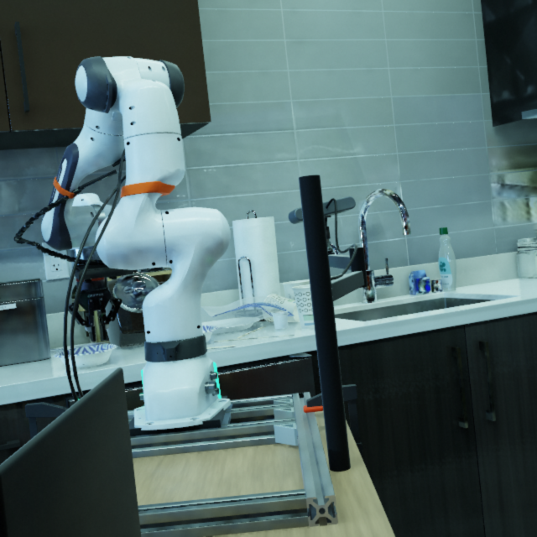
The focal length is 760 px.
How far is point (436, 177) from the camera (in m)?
2.85
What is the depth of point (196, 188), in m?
2.49
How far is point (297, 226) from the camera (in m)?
2.62
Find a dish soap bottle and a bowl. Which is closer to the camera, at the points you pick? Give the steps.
Dish soap bottle: at (446, 258), depth ≈ 272.3 cm
Bowl: at (98, 355), depth ≈ 180.6 cm
Compare the depths: 180.6 < 272.3
Answer: bowl
